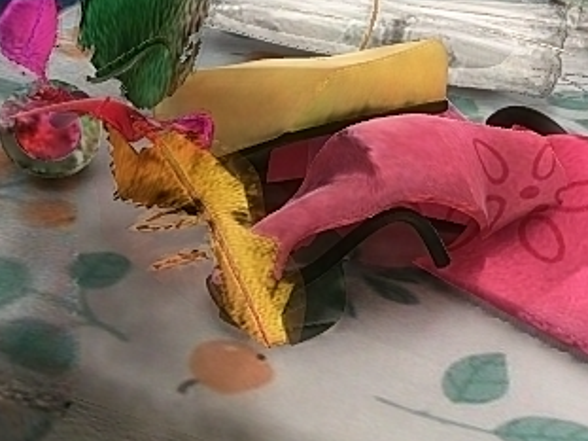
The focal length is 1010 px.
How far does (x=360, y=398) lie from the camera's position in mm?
305

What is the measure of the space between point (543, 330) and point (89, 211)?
17.1 centimetres

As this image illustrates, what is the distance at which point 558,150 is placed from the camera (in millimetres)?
365

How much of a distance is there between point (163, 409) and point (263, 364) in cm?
3.6

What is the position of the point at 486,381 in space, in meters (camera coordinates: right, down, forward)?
(0.062, 0.052, 0.320)

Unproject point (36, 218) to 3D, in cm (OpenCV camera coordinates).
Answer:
(-9.2, -0.1, 37.0)

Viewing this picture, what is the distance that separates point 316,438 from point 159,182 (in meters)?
0.089

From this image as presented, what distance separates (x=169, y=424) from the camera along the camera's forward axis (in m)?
0.288

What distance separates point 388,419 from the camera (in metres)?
0.298

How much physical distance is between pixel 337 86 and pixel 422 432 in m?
0.121

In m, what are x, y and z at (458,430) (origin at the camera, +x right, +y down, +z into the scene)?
(0.049, 0.062, 0.297)

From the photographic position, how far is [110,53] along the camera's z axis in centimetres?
33.1

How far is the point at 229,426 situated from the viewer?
11.29 inches

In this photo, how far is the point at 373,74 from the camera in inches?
14.39

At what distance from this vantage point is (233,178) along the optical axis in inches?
11.61

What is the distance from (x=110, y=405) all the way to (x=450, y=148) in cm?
13.9

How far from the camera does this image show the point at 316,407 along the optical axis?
298mm
